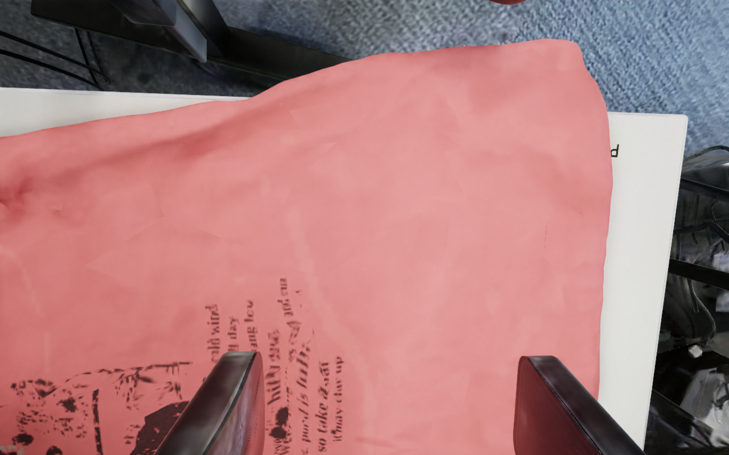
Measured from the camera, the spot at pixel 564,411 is 6.2 centimetres away.
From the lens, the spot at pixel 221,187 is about 19.7 centimetres away.
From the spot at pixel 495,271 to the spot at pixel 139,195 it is 17.9 centimetres.
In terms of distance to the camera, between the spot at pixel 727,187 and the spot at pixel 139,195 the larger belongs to the spot at pixel 727,187.
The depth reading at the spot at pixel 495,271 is 22.0 centimetres.
